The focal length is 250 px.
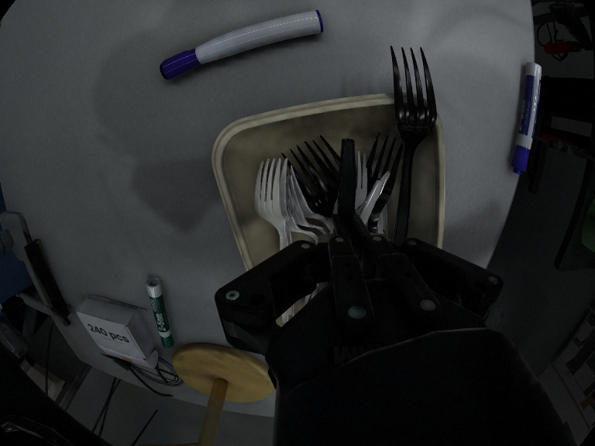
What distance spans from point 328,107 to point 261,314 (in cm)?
11.4

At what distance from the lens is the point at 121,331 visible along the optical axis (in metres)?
0.254

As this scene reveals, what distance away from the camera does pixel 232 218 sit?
0.528 ft

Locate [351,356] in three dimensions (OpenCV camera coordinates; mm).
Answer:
(16, 39, 65)

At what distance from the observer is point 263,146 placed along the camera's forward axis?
0.593 ft

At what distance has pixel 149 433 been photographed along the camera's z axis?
622 millimetres

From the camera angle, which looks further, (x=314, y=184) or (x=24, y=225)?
(x=24, y=225)

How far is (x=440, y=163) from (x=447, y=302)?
9.9 centimetres

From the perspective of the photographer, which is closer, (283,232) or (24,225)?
(283,232)

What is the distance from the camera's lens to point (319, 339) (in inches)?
2.82

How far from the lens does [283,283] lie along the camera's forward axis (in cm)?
10.8

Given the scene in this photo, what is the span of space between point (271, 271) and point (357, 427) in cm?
7.7

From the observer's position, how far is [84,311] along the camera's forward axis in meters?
0.253

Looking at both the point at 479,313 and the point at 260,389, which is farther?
the point at 260,389

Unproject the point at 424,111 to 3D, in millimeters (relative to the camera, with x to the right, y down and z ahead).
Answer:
(76, -66, 124)

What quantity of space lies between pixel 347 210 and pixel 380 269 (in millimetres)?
67

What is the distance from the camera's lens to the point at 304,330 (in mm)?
76

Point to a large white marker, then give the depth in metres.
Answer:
(257, 32), 0.137 metres

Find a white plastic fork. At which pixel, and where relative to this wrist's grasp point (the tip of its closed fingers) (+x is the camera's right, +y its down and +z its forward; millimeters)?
(272,206), offset (-51, -14, 1)

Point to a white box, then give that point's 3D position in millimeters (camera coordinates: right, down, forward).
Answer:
[135, 340], at (-220, 160, 261)

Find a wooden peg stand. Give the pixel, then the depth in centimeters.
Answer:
[222, 365], 29.5 centimeters
